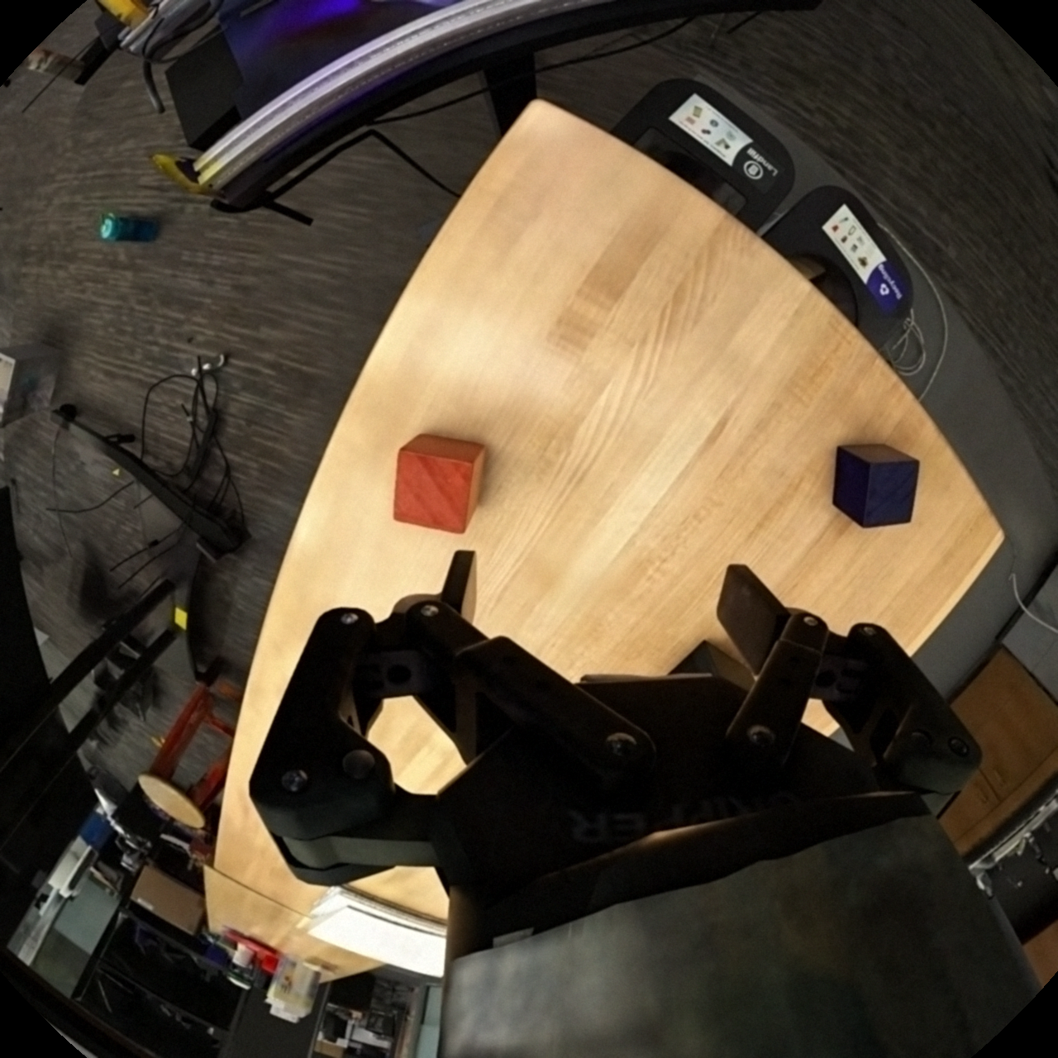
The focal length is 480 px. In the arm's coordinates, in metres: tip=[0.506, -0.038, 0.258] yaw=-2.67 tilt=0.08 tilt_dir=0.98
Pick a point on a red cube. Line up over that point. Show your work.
Red cube: at (451, 484)
Spot straight below the gripper: (582, 446)
Error right in the image: about -0.082 m
Error up in the image: about -0.018 m
Image right, in the arm's axes = (cos(yaw), sin(yaw)) = (cos(-2.67), sin(-2.67)) = (-0.891, -0.454)
Image up, in the arm's axes = (-sin(yaw), cos(yaw)) = (0.454, -0.891)
Move = error right * image right + error up * image up = -0.082 * (-0.891, -0.454) + (-0.018) * (0.454, -0.891) = (0.065, 0.053) m
Target = tip + move = (0.506, -0.038) + (0.065, 0.053) = (0.571, 0.015) m
Distance to move = sqrt(0.065^2 + 0.053^2) = 0.084 m
Already lined up (within 0.02 m)? 0.084 >= 0.02, so no
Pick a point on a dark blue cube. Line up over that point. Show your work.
Dark blue cube: at (883, 485)
Spot straight below the gripper: (582, 446)
Error right in the image: about 0.216 m
Error up in the image: about 0.012 m (measured parallel to the ground, though from here the point appears below the landing spot)
Image right, in the arm's axes = (cos(yaw), sin(yaw)) = (cos(-2.67), sin(-2.67)) = (-0.891, -0.454)
Image up, in the arm's axes = (-sin(yaw), cos(yaw)) = (0.454, -0.891)
Move = error right * image right + error up * image up = 0.216 * (-0.891, -0.454) + 0.012 * (0.454, -0.891) = (-0.187, -0.109) m
Target = tip + move = (0.506, -0.038) + (-0.187, -0.109) = (0.319, -0.147) m
Distance to move = sqrt((-0.187)^2 + (-0.109)^2) = 0.216 m
Already lined up (within 0.02 m)? 0.216 >= 0.02, so no
